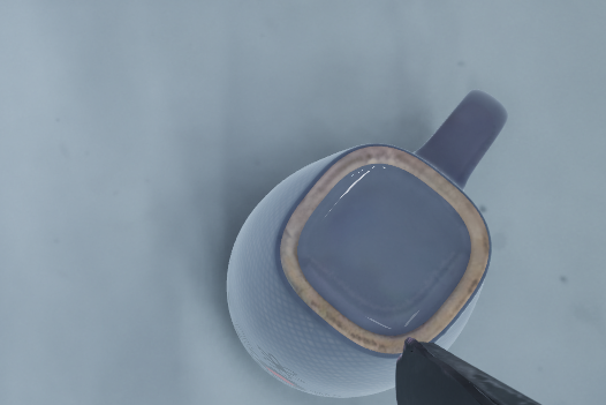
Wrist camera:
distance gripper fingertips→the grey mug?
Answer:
70 millimeters, roughly.
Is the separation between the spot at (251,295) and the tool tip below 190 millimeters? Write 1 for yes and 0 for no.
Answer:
1
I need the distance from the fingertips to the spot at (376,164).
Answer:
Around 77 millimeters to the spot at (376,164).
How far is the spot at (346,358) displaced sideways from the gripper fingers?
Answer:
44 millimeters right to line up with the spot at (346,358).
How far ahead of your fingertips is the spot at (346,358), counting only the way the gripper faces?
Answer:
Something like 25 millimeters.
